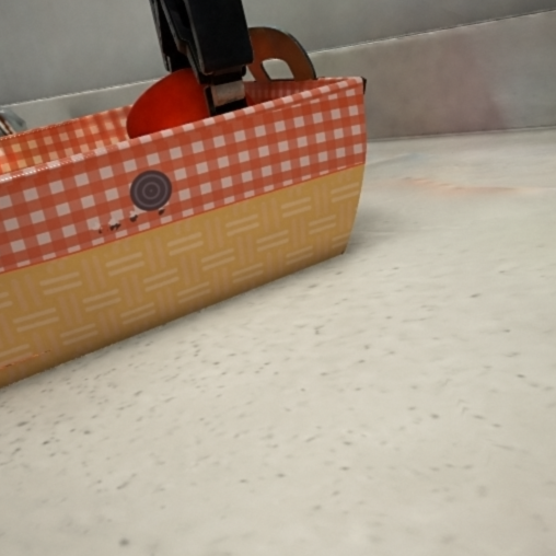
1. If I'm looking through this camera, how far away is pixel (123, 349), in inches? Answer in a sentence.
The distance between the lens and pixel (123, 349) is 12.8 in.
2. Compare the depth of pixel (466, 136) and pixel (226, 495); which is closer to the camera? Answer in a sentence.
In the comparison between pixel (466, 136) and pixel (226, 495), the closer to the camera is pixel (226, 495).
3. How long would a straight line from pixel (36, 197) to pixel (177, 319) be, in inches? Answer in a sentence.
The vector from pixel (36, 197) to pixel (177, 319) has a length of 4.0 in.
4. Work out how far pixel (466, 49) is from the camera's viewpoint. Answer in inches. Answer in a sentence.
Along the camera's viewing axis, pixel (466, 49) is 22.1 in out.
5. How much is the distance from pixel (123, 349) to pixel (466, 49), in inches? Answer in a sentence.
The vector from pixel (123, 349) to pixel (466, 49) has a length of 15.9 in.
6. For my depth test, please say which of pixel (36, 197) and pixel (464, 158) is the farther object. Answer in a sentence.
Between pixel (36, 197) and pixel (464, 158), the object deeper in the scene is pixel (464, 158).
7. Tell me how far into the scene pixel (177, 319) sits, measured from the camera. Answer in inches. Answer in a sentence.
The camera depth at pixel (177, 319) is 13.6 in.
